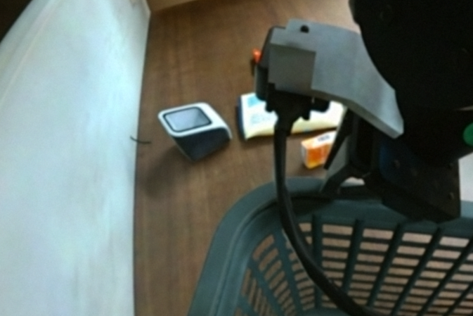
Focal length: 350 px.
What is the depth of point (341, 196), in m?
0.253
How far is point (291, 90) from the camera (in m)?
0.162
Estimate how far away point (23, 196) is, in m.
0.321
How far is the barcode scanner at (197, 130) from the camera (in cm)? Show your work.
Real size ≈ 10.6 cm
Edges: (182, 106), (211, 151)
Size in the image = √((211 − 182)² + (151 − 106)²) = 54 px
Depth = focal length × real size ÷ size in the image = 350 × 10.6 ÷ 54 = 68.7 cm
